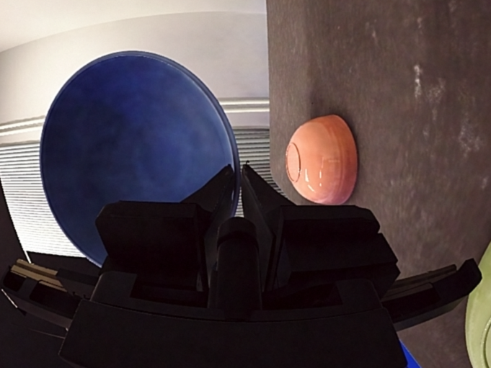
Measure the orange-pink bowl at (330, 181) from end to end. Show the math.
True size ~ 13.1 cm
Edge pixels: (321, 116), (321, 203)
Size in pixels = 203 - 116 = 87 px
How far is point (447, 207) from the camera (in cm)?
16.4
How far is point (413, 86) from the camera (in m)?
0.199
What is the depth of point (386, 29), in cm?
22.1
